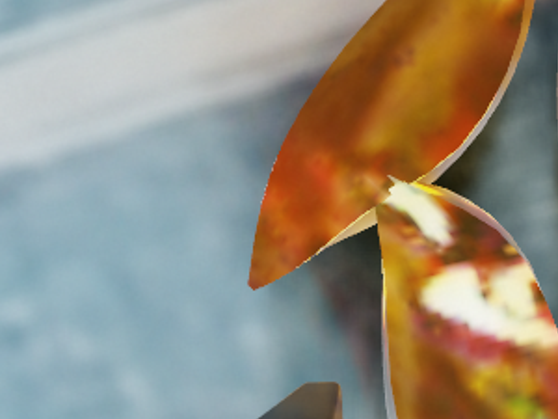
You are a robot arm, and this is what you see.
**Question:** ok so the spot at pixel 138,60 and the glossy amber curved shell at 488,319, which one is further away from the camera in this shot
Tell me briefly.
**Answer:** The spot at pixel 138,60.

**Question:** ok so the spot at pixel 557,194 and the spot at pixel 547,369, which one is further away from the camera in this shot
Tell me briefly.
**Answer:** The spot at pixel 557,194.

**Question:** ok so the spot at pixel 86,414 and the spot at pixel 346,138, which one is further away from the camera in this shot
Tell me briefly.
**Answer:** The spot at pixel 86,414.

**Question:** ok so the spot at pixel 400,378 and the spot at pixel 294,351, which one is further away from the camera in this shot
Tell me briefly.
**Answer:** The spot at pixel 294,351.

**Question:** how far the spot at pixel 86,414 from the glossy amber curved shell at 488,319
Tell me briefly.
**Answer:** Best guess: 65 millimetres.

